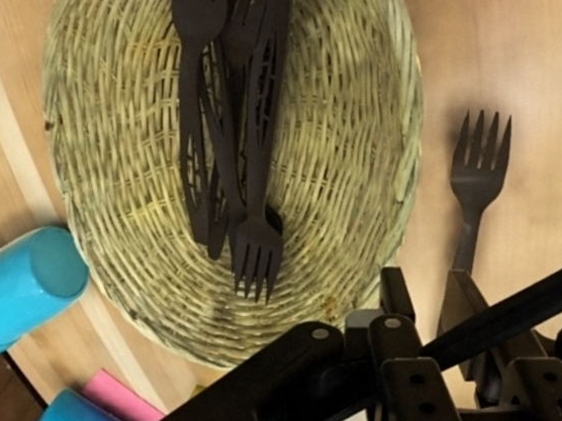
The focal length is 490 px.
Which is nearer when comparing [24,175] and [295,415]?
[295,415]

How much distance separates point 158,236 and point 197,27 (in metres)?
0.122

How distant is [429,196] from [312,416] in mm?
141

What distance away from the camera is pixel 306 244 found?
0.246 m

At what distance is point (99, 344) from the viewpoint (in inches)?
15.20

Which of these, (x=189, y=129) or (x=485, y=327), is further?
(x=189, y=129)

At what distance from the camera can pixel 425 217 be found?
0.231 meters

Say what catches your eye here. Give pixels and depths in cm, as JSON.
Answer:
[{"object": "black plastic utensil", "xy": [469, 184], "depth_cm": 21.3}, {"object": "blue cup", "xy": [48, 278], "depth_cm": 28.8}, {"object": "dark fork", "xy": [192, 14], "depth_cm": 18.5}]

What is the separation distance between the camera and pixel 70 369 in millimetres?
431

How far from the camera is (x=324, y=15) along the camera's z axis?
18.5cm

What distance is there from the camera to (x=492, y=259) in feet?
0.757

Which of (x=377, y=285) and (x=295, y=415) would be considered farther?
(x=377, y=285)

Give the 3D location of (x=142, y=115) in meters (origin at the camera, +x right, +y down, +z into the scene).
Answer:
(-0.068, -0.047, 0.232)

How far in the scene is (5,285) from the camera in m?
0.285

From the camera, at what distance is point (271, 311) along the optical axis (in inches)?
10.18

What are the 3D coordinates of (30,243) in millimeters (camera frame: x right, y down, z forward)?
(-160, 18, 285)

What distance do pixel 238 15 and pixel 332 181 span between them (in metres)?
0.087

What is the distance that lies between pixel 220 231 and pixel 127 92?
3.39 inches
